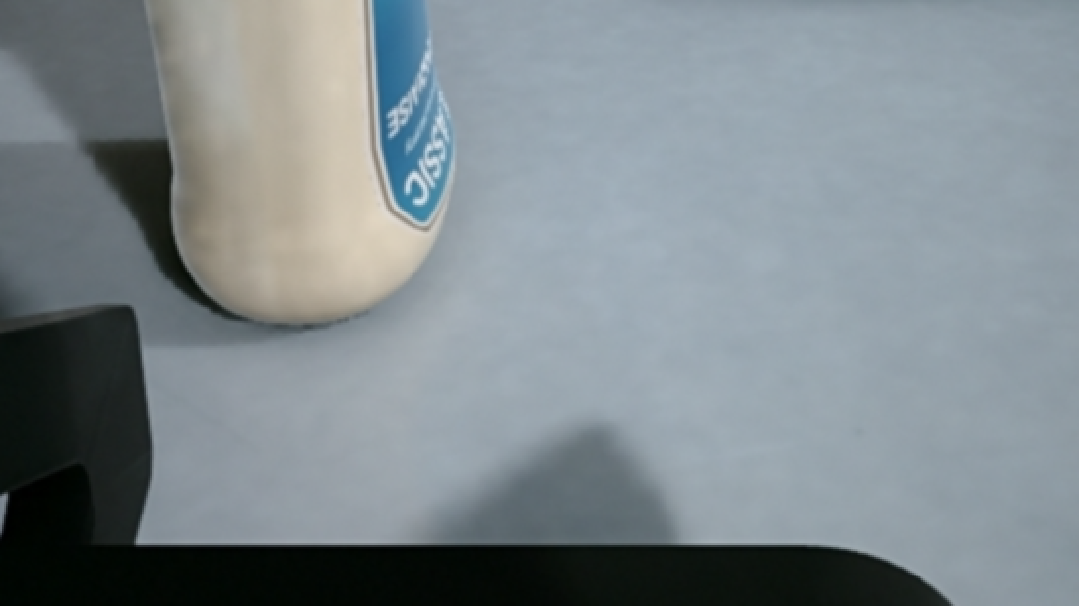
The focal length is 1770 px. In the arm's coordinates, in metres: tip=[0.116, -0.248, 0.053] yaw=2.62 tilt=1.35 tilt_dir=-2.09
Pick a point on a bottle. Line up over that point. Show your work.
Bottle: pixel (292, 199)
Where the gripper would land: below the picture
Error right in the picture ≈ -0.059 m
Error up in the picture ≈ 0.115 m
Picture right, in the arm's axes = (cos(yaw), sin(yaw)) = (cos(2.62), sin(2.62)) = (-0.867, 0.498)
Picture up, in the arm's axes = (-sin(yaw), cos(yaw)) = (-0.498, -0.867)
Move = error right × picture right + error up × picture up = -0.059 × (-0.867, 0.498) + 0.115 × (-0.498, -0.867) = (-0.006, -0.129) m
Goal = tip + move = (0.116, -0.248) + (-0.006, -0.129) = (0.110, -0.377) m
Distance to move = √((-0.006)² + (-0.129)²) = 0.129 m
Lined up already (within 0.02 m)? 0.129 ≥ 0.02, so no
